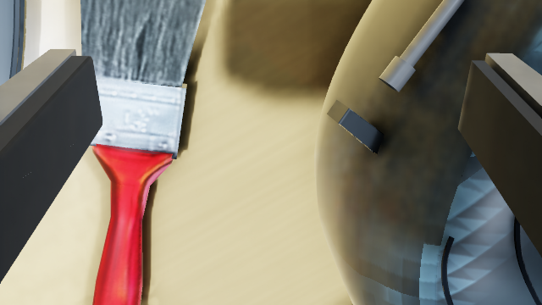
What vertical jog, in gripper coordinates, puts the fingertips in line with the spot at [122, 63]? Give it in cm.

The gripper should go 3.7 centimetres down.

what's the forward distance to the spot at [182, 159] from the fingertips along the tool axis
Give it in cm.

Around 12.0 centimetres to go.

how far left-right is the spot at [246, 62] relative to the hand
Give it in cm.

Maybe 1.3 centimetres to the left.

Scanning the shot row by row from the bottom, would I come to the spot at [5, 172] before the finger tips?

Yes.

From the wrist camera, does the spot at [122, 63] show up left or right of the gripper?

Left, that's it.

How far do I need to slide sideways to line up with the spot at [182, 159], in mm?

Maybe 42 millimetres to the left.

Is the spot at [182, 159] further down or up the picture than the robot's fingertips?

The spot at [182, 159] is further down in the picture.

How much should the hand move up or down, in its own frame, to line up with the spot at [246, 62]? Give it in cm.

Move 4.3 centimetres down.

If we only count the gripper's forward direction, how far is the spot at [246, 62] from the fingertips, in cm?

Around 13.3 centimetres to go.

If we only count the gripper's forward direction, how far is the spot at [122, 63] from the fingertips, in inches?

4.5 inches or so.

